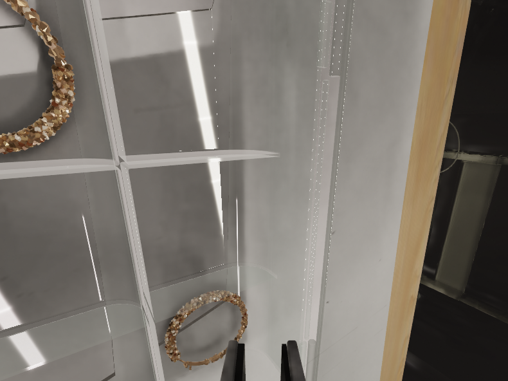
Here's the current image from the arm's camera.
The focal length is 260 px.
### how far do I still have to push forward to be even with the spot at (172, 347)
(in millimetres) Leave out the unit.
9

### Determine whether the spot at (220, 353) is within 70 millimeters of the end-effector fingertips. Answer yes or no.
yes

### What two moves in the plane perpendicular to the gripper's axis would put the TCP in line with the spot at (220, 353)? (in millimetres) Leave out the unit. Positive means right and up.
-23, -17

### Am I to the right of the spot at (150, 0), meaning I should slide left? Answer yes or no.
yes

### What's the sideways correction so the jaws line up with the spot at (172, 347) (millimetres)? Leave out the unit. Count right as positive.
-44

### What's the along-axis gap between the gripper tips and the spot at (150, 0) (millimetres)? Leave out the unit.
19

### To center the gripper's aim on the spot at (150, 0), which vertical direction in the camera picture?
up

